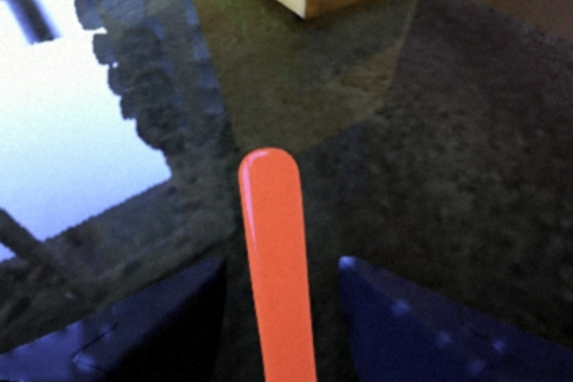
The approach depth from the fingertips to the orange knife at (262,195) is about 33 mm.
In the end effector's own frame, reaching the spot at pixel (337,3) takes a move of 35 mm to the right, 106 mm up and 131 mm forward.
As shown by the wrist cam, the gripper reaches the orange knife at (262,195) in aim by moving up.
The left-right offset of the orange knife at (262,195) with respect to the end effector is 6 mm to the left.
